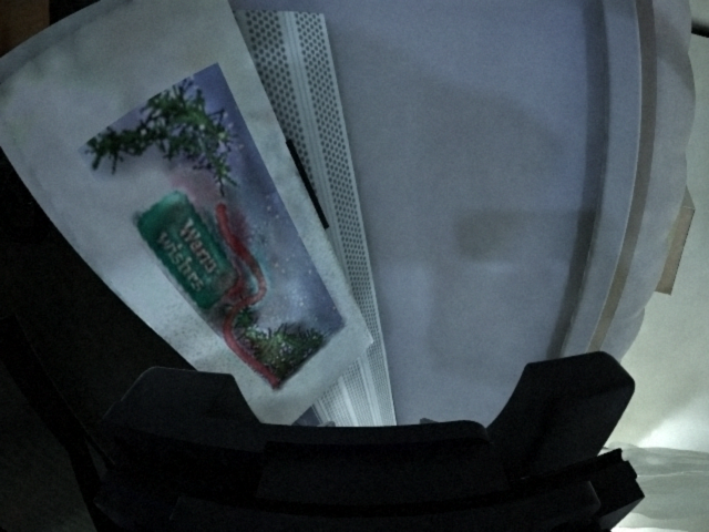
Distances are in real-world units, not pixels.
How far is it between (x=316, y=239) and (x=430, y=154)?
98 millimetres

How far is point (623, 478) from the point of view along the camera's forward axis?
0.027 m

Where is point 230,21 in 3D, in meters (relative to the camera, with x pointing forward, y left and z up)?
(0.124, 0.064, 0.126)

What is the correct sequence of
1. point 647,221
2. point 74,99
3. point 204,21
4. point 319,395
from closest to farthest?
point 74,99 → point 204,21 → point 647,221 → point 319,395

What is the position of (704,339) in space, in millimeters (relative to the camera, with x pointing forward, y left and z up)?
(419, -826, -174)

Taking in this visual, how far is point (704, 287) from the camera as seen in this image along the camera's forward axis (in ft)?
1.280

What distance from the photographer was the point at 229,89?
0.456 ft

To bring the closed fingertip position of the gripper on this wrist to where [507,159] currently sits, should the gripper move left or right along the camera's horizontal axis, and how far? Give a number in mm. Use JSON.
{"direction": "right", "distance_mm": 84}

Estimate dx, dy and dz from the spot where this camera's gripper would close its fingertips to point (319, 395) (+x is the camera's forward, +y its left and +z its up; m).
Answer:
(0.115, 0.042, -0.031)

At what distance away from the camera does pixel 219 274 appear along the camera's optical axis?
6.69 inches

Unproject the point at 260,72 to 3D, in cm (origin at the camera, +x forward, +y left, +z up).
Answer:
(15.8, 5.4, 11.2)

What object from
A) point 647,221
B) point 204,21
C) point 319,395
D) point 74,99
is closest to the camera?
point 74,99

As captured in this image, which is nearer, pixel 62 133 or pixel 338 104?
pixel 62 133

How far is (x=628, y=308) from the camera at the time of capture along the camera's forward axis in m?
0.205

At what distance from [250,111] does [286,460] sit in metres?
0.165

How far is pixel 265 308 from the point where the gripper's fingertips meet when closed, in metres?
0.101

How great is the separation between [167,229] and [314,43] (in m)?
0.154

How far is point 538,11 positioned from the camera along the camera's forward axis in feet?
0.377

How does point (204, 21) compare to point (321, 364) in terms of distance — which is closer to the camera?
point (204, 21)

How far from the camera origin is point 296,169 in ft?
0.598

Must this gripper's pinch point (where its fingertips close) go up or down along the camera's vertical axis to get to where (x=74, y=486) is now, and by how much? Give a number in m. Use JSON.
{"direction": "down", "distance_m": 0.467}

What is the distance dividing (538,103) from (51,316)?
30.78 inches

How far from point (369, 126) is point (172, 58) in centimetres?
14.8

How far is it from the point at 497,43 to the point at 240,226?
0.595 feet

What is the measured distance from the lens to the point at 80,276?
47.6 cm

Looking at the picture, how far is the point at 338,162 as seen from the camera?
23.0cm

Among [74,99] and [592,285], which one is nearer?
[74,99]
